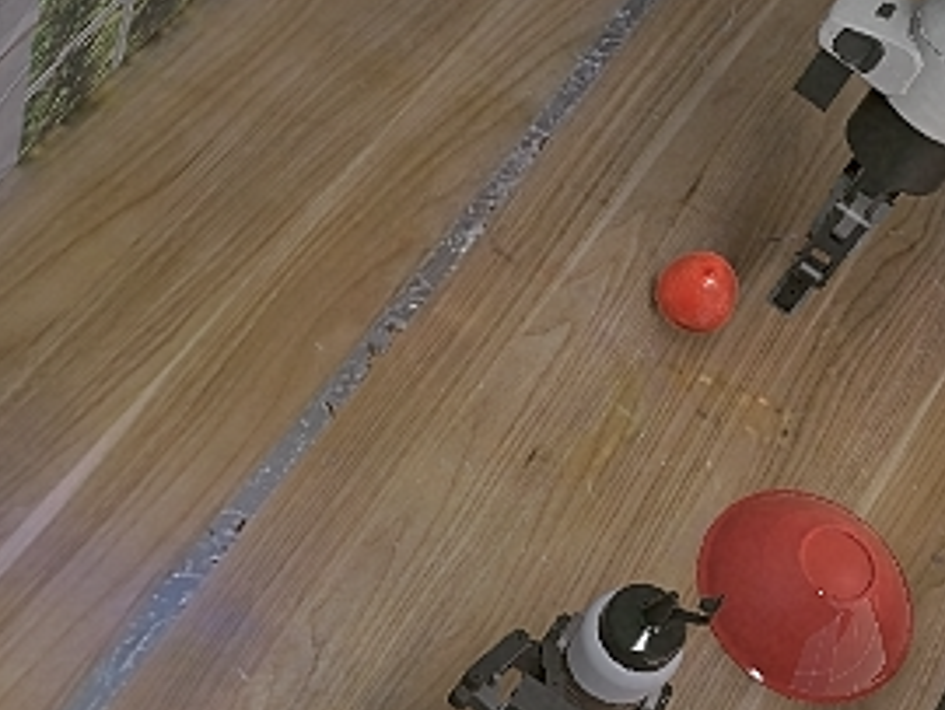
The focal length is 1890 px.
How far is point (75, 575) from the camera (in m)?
1.19
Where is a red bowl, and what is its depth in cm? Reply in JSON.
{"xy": [845, 613], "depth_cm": 127.2}
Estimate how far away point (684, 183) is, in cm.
147.7
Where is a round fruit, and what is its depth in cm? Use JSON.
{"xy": [698, 292], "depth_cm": 136.7}
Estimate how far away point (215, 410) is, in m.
1.27
